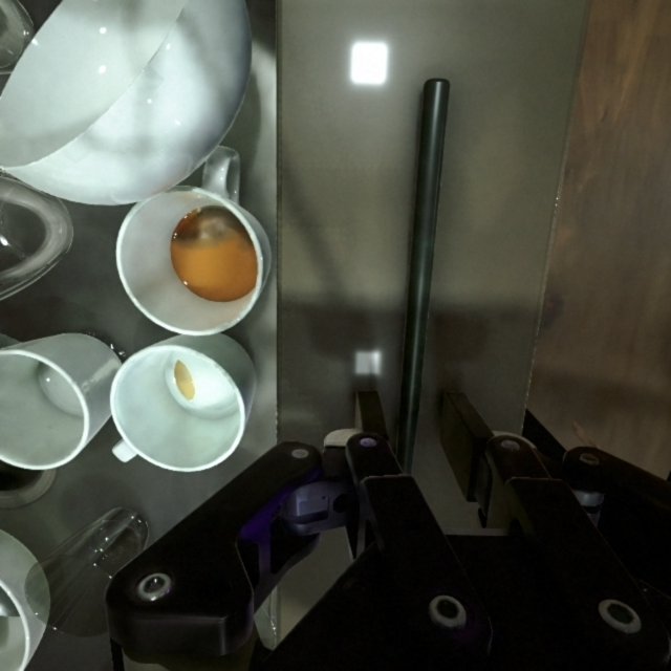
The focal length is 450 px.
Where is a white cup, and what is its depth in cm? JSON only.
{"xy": [163, 251], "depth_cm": 31.2}
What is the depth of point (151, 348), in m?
0.28
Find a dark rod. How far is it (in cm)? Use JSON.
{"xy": [427, 217], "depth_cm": 14.0}
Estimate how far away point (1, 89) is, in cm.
30.2
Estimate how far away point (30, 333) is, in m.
0.36
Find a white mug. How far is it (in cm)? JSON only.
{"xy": [154, 399], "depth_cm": 33.8}
